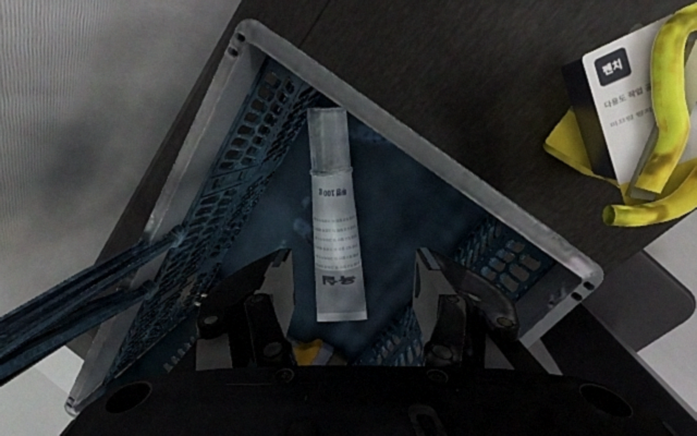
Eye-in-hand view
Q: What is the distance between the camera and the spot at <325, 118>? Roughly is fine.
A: ~10 inches
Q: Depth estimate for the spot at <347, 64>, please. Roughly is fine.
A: ~11 inches
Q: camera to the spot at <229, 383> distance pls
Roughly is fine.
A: ~2 inches
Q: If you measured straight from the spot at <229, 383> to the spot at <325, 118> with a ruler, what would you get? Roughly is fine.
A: ~9 inches
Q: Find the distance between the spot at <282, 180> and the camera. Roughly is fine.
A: ~12 inches
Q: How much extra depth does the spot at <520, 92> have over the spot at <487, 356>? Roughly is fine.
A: ~7 inches
